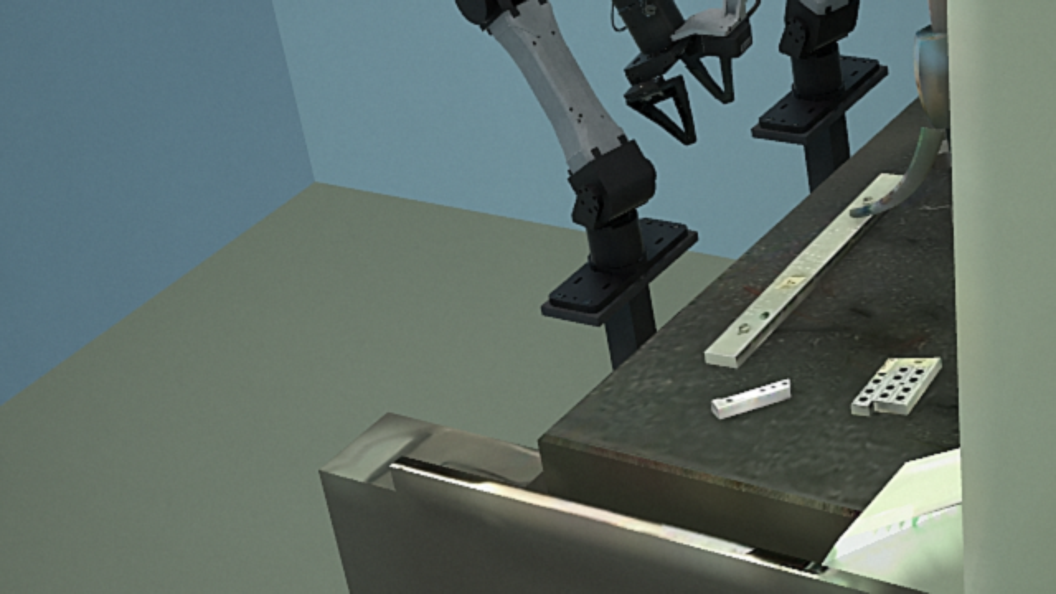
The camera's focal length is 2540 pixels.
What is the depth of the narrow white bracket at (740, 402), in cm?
266.4
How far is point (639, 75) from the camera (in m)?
2.658
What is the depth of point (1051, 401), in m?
2.057
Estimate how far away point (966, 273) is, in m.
2.053
